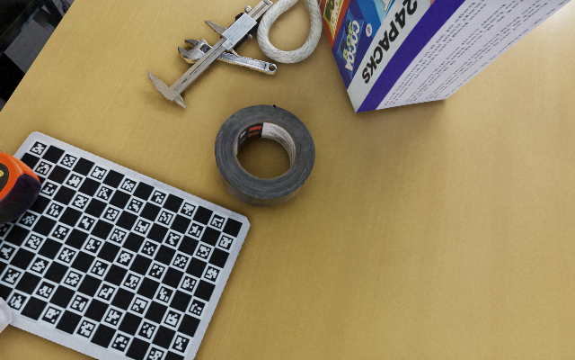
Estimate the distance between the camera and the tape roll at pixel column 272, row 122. 16.4 inches.
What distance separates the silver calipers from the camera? 19.2 inches.
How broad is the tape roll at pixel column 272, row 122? 4.9 inches.
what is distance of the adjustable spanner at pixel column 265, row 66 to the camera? 19.2 inches.
